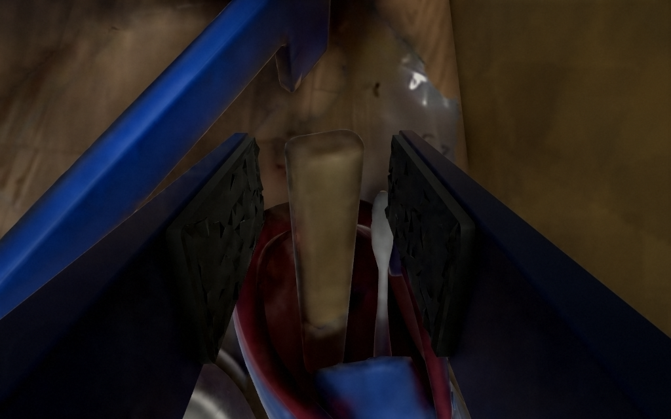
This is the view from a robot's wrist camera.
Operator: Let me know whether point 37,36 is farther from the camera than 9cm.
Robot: yes
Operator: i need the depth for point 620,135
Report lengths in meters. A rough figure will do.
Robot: 0.11m
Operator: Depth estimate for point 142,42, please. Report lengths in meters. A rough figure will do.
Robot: 0.20m
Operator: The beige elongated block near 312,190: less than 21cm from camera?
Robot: yes
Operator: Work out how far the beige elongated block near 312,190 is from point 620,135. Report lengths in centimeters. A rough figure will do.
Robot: 11cm
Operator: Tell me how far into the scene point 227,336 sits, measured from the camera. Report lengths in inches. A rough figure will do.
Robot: 7in
